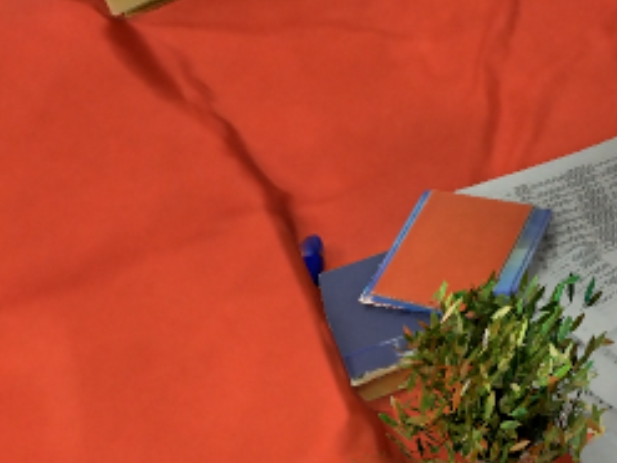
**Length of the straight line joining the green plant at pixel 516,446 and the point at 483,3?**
I'd say 95 cm.

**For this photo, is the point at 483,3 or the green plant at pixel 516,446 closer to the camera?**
It's the green plant at pixel 516,446.

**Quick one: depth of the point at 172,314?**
I'd estimate 148 cm.

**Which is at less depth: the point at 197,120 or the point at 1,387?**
The point at 1,387 is closer.

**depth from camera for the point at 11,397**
The camera is 150 cm from the point at 11,397.

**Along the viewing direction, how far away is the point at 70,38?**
It's roughly 203 cm from the lens.

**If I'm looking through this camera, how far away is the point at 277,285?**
That's 142 cm.

